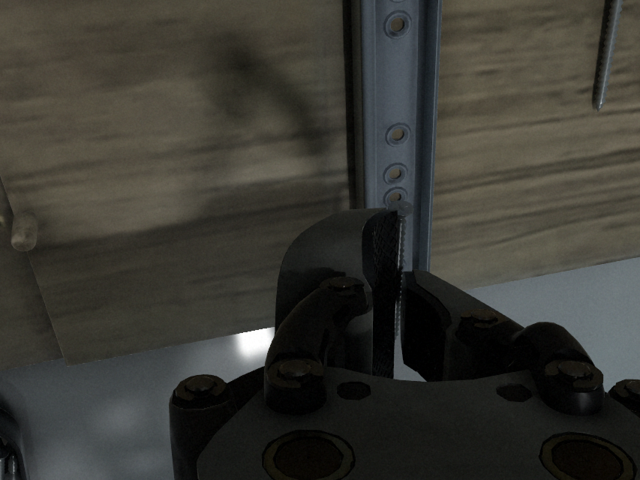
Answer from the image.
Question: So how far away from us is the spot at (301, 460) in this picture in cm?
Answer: approx. 10.4 cm

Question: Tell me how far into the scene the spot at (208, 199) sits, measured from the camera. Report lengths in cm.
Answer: approx. 20.9 cm

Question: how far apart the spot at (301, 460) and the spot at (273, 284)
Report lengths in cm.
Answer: approx. 12.9 cm

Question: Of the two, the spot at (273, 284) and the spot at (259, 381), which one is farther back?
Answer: the spot at (273, 284)

